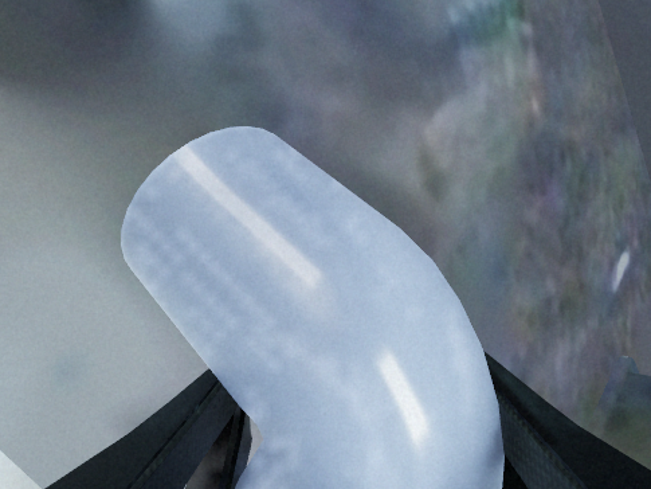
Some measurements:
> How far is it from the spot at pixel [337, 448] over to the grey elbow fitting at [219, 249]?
36 millimetres
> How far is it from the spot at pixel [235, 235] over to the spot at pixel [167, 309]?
24 millimetres
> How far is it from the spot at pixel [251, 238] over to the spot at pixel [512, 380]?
59 millimetres
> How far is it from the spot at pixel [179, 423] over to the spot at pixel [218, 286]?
23 millimetres
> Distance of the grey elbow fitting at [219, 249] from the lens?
66 millimetres
